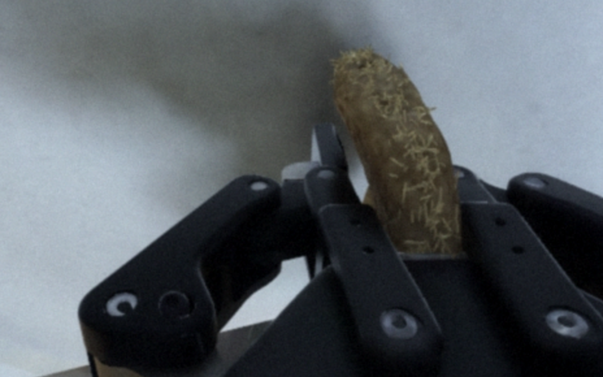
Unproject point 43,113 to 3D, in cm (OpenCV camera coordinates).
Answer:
(-9.3, -2.7, 15.8)

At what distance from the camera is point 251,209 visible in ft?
0.362

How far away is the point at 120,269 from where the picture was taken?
0.291 feet

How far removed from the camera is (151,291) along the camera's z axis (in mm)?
84

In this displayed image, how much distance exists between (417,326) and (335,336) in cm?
1.4

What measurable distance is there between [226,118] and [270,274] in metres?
0.066

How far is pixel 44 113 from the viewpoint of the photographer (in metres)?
0.158

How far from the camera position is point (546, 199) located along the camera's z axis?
0.118 meters

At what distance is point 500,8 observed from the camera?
0.139m

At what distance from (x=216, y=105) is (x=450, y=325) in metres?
0.108

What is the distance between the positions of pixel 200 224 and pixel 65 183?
0.384 ft

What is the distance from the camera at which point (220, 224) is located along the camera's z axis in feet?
0.337

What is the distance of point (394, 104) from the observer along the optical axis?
0.110 meters

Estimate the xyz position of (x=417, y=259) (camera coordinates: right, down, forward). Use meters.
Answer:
(0.023, 0.014, 0.099)

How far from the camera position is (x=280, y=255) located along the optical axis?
125 millimetres

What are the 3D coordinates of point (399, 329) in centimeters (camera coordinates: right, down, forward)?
(1.4, 2.0, 7.4)
